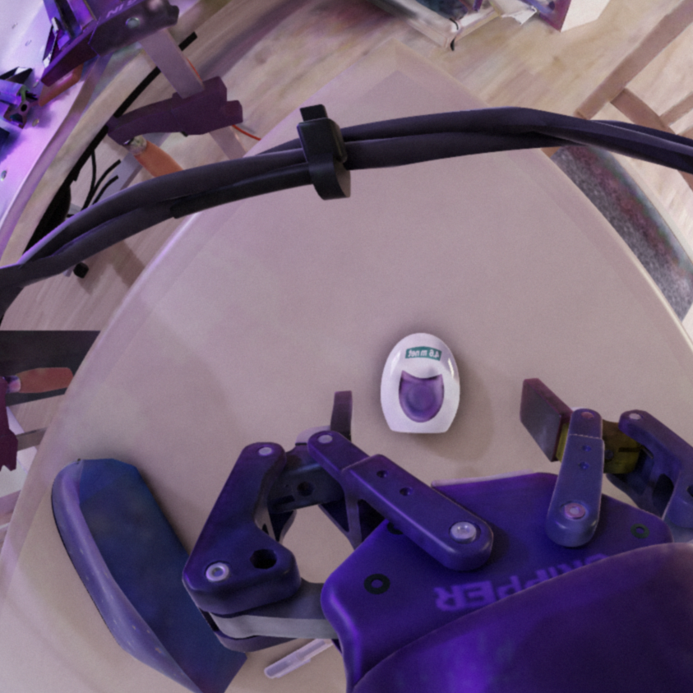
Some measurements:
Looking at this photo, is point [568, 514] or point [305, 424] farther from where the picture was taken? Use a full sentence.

Of point [568, 514] and point [305, 424], the more remote from the camera is point [305, 424].

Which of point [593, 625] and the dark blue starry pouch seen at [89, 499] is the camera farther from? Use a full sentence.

Between point [593, 625] and the dark blue starry pouch seen at [89, 499], the greater distance from the camera belongs to the dark blue starry pouch seen at [89, 499].

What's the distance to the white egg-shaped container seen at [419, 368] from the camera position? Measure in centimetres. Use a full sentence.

From the lens, the white egg-shaped container seen at [419, 368] is about 18 centimetres away.

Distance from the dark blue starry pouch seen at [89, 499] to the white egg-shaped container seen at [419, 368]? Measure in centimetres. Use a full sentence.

The distance separating the white egg-shaped container seen at [419, 368] and the dark blue starry pouch seen at [89, 499] is roughly 19 centimetres.

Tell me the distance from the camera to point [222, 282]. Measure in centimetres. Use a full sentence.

Judging by eye, point [222, 282] is 20 centimetres from the camera.

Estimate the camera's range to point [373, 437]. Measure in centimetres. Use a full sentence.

Along the camera's viewing axis, point [373, 437] is 20 centimetres out.

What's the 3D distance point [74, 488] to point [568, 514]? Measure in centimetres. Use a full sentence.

The vector from point [74, 488] to point [568, 514] has a length of 23 centimetres.

